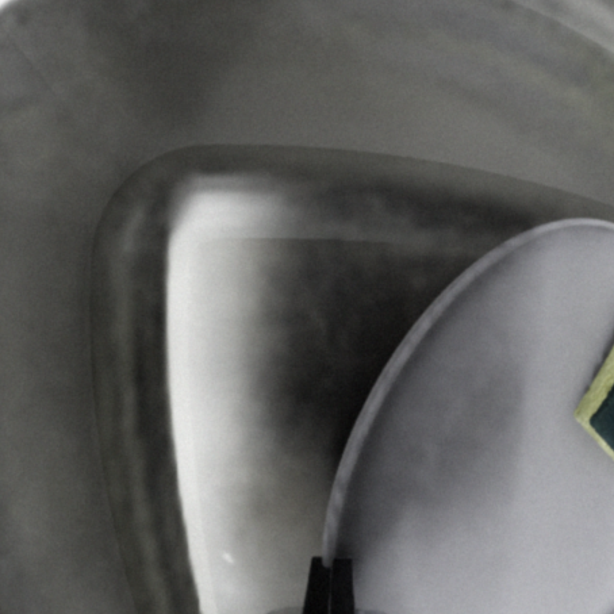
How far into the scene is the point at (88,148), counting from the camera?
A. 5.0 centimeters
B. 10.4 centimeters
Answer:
B
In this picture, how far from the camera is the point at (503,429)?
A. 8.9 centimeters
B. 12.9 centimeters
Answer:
B
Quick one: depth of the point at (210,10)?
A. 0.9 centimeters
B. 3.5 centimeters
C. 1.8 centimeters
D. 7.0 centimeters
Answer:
D
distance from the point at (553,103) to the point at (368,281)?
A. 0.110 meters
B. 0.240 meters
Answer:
A
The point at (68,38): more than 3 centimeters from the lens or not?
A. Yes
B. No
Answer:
A
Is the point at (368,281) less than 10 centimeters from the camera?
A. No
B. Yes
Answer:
A
